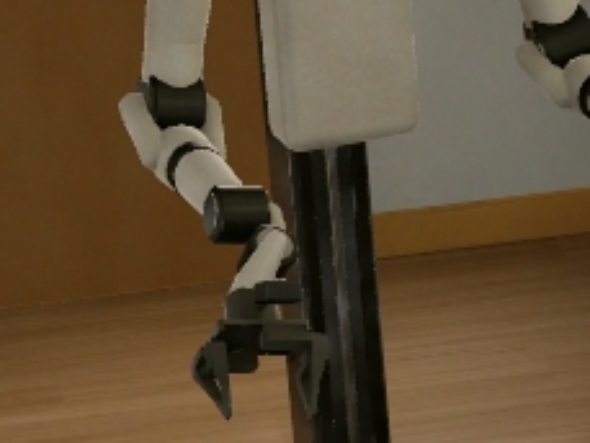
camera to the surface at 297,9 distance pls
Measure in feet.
14.8 feet
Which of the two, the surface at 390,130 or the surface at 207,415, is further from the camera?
the surface at 207,415
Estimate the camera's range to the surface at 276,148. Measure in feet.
15.6 feet
